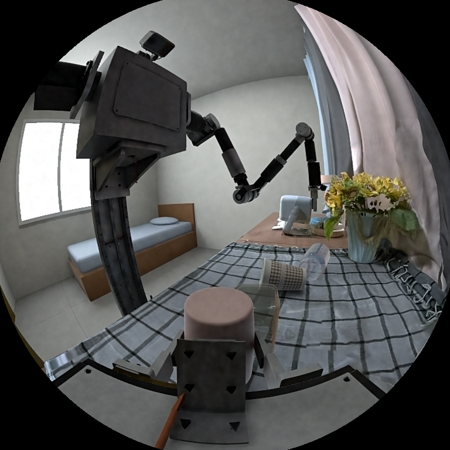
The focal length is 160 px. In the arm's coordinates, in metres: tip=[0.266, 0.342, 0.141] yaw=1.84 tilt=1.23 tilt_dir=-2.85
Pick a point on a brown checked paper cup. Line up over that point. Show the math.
Brown checked paper cup: pixel (280, 273)
Spot straight below the gripper: (223, 370)
Offset right in the picture: about 0.117 m
Offset up in the picture: about 0.167 m
Picture right, in the arm's axes = (cos(yaw), sin(yaw)) = (cos(1.84), sin(1.84)) = (-0.266, 0.964)
Picture up, in the arm's axes = (-sin(yaw), cos(yaw)) = (-0.964, -0.266)
Move = offset right * picture right + offset up * picture up = 0.117 * (-0.266, 0.964) + 0.167 * (-0.964, -0.266) = (-0.192, 0.068) m
Goal = tip + move = (0.266, 0.342) + (-0.192, 0.068) = (0.074, 0.410) m
Distance to move = sqrt((-0.192)^2 + 0.068^2) = 0.204 m
Lined up before the move (within 0.02 m)? 0.204 >= 0.02, so no
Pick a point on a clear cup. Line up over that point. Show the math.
Clear cup: pixel (312, 258)
Spot straight below the gripper: (223, 370)
Offset right in the picture: about 0.204 m
Offset up in the picture: about 0.193 m
Picture right, in the arm's axes = (cos(yaw), sin(yaw)) = (cos(1.84), sin(1.84)) = (-0.266, 0.964)
Picture up, in the arm's axes = (-sin(yaw), cos(yaw)) = (-0.964, -0.266)
Move = offset right * picture right + offset up * picture up = 0.204 * (-0.266, 0.964) + 0.193 * (-0.964, -0.266) = (-0.240, 0.145) m
Goal = tip + move = (0.266, 0.342) + (-0.240, 0.145) = (0.026, 0.487) m
Distance to move = sqrt((-0.240)^2 + 0.145^2) = 0.280 m
Lined up before the move (within 0.02 m)? 0.280 >= 0.02, so no
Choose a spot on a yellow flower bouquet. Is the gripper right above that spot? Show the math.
Yellow flower bouquet: pixel (352, 194)
Spot straight below the gripper: (223, 370)
Offset right in the picture: about 0.354 m
Offset up in the picture: about 0.234 m
Picture right, in the arm's axes = (cos(yaw), sin(yaw)) = (cos(1.84), sin(1.84)) = (-0.266, 0.964)
Picture up, in the arm's axes = (-sin(yaw), cos(yaw)) = (-0.964, -0.266)
Move = offset right * picture right + offset up * picture up = 0.354 * (-0.266, 0.964) + 0.234 * (-0.964, -0.266) = (-0.320, 0.279) m
Goal = tip + move = (0.266, 0.342) + (-0.320, 0.279) = (-0.054, 0.621) m
Distance to move = sqrt((-0.320)^2 + 0.279^2) = 0.425 m
Lined up (within 0.02 m)? 0.425 >= 0.02, so no
